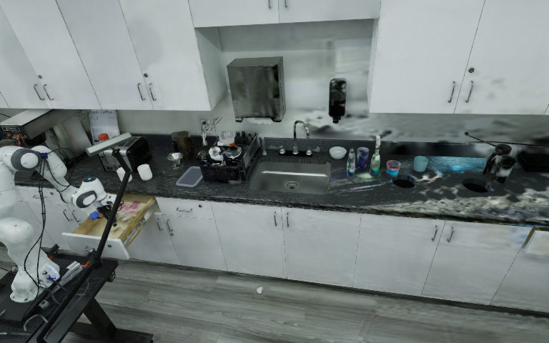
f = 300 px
How far off is the spot at pixel (314, 35) from whoever took this picture? Tell me briefly. The spot at pixel (314, 35) sits about 1.84 metres away.
Please tell me the depth of the base cabinet door located at (404, 269) as seen from the camera. Tell me briefly. 1.95 metres from the camera.
does the closed drawer located at (185, 205) sit further than 0.9 metres away from the lens yes
whether the spot at pixel (87, 122) is farther from the viewer than the spot at pixel (159, 221) yes
Identify the one closer to the camera: the spot at pixel (217, 164) or the spot at pixel (7, 225). Tell me briefly. That's the spot at pixel (7, 225).
Calculate the distance from the spot at pixel (159, 221) to the base cabinet door located at (404, 269). Tell me briefly. 1.71 metres or so.
How far into the scene is the spot at pixel (216, 42), counting from the camera? Tell me briefly. Its depth is about 1.92 metres.
